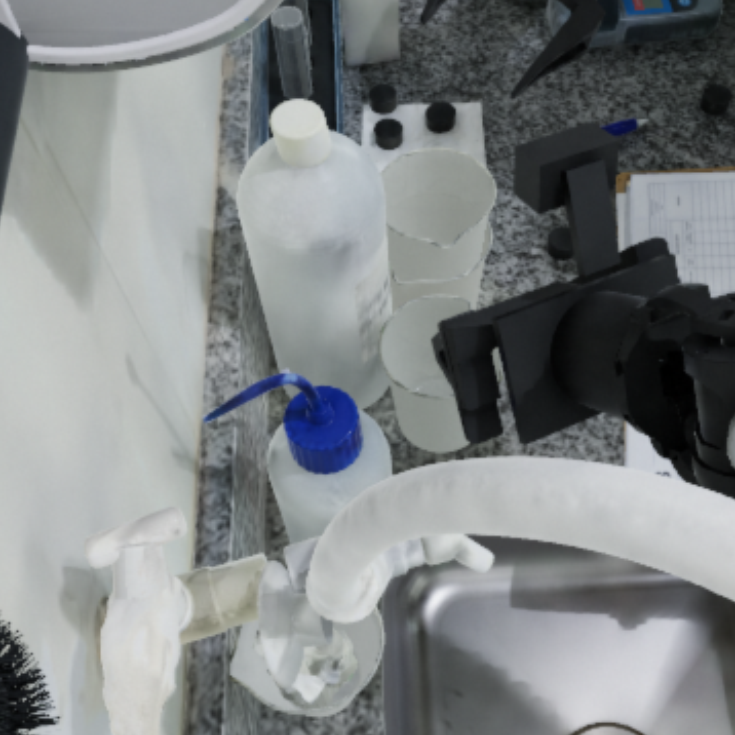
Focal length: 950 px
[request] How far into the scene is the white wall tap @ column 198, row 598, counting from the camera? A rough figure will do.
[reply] approximately 38 cm
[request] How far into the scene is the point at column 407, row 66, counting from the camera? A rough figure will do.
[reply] approximately 90 cm
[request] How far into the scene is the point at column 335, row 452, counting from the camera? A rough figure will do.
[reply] approximately 49 cm
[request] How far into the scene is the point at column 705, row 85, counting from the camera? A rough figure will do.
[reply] approximately 87 cm
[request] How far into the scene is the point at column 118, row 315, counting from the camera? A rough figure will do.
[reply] approximately 45 cm
